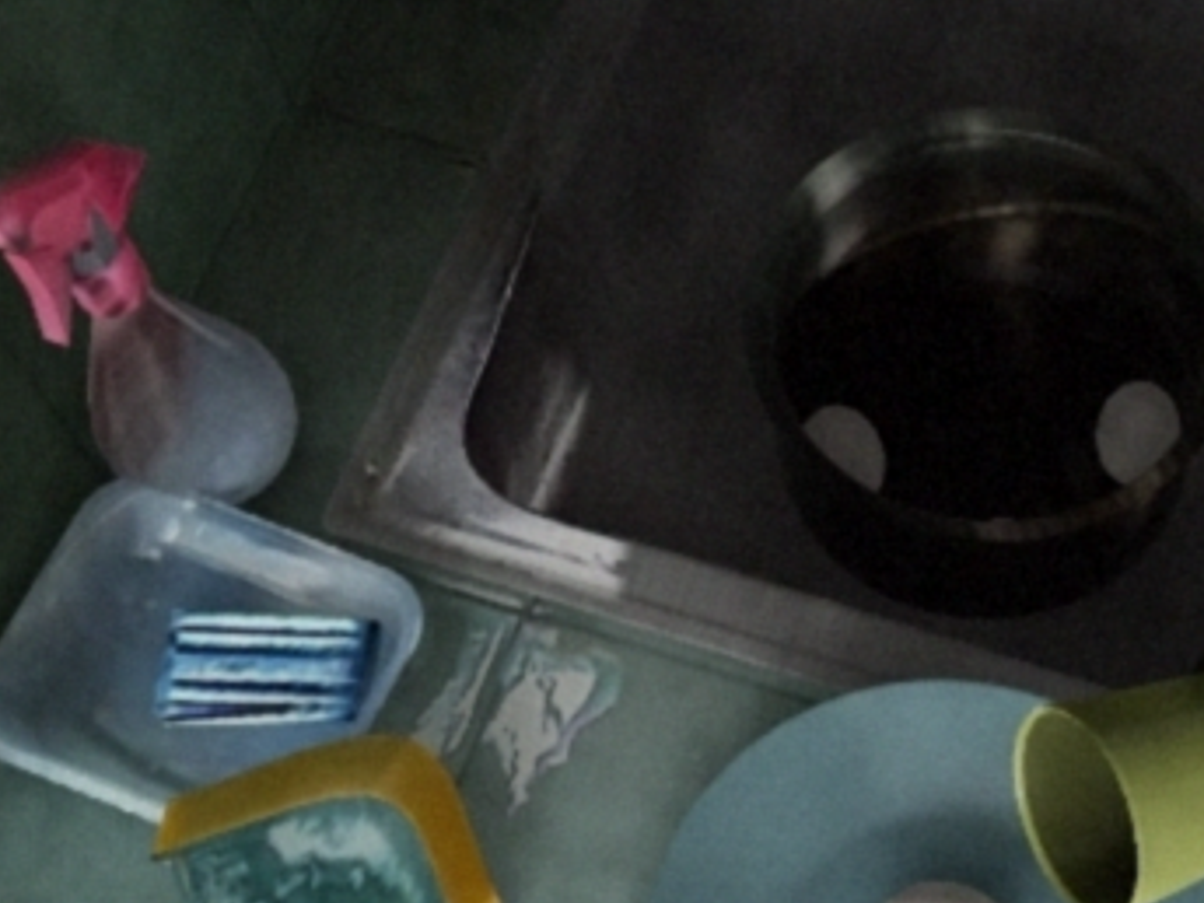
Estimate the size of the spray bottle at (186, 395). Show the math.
Real size ≈ 8.8 cm
Edge pixels: (91, 373), (297, 422)
Apparent size = √((297 - 91)² + (422 - 373)²) = 212 px
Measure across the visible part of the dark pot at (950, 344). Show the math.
Real size ≈ 24.0 cm
Edge pixels: (927, 115), (1077, 599)
Apparent size = √((1077 - 927)² + (599 - 115)²) = 507 px
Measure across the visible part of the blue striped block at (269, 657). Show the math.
Real size ≈ 4.6 cm
Edge pixels: (266, 724), (272, 616)
Apparent size = √((272 - 266)² + (724 - 616)²) = 108 px
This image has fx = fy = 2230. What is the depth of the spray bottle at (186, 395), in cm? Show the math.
Depth = focal length × real size / apparent size = 2230 × 8.8 / 212 = 92.6 cm
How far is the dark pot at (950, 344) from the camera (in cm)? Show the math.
Depth = focal length × real size / apparent size = 2230 × 24.0 / 507 = 105.6 cm
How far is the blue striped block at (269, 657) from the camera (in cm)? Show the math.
Depth = focal length × real size / apparent size = 2230 × 4.6 / 108 = 95.0 cm
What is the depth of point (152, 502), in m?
0.938
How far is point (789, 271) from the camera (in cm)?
105.6
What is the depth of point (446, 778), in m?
0.869
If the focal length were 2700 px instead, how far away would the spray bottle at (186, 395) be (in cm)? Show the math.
Depth = focal length × real size / apparent size = 2700 × 8.8 / 212 = 112.1 cm
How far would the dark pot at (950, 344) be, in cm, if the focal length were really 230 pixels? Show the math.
Depth = focal length × real size / apparent size = 230 × 24.0 / 507 = 10.9 cm
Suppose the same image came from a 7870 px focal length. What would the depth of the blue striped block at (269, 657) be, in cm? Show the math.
Depth = focal length × real size / apparent size = 7870 × 4.6 / 108 = 335.2 cm
